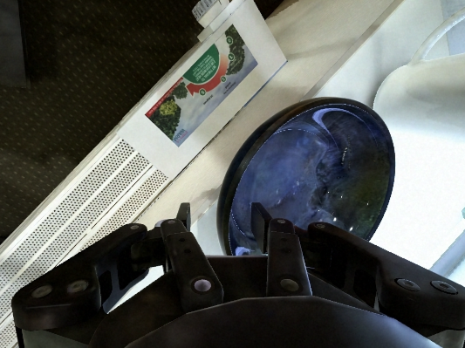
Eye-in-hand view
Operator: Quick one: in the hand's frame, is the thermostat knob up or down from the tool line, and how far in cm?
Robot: Up by 25.9 centimetres
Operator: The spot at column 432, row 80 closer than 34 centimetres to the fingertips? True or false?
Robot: True
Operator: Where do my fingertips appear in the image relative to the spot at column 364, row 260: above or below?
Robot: Above
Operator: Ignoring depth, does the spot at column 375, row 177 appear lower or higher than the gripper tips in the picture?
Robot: Higher
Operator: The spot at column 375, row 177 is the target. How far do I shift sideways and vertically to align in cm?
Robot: Right by 16.4 centimetres, up by 1.6 centimetres
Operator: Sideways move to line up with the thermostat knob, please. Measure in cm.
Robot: Left by 1.3 centimetres
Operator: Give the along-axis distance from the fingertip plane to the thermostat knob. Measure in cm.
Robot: About 21.9 centimetres
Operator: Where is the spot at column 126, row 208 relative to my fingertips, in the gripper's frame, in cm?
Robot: Left by 14.9 centimetres, down by 6.4 centimetres, forward by 19.5 centimetres
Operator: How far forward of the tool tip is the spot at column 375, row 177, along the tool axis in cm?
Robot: About 6.0 centimetres
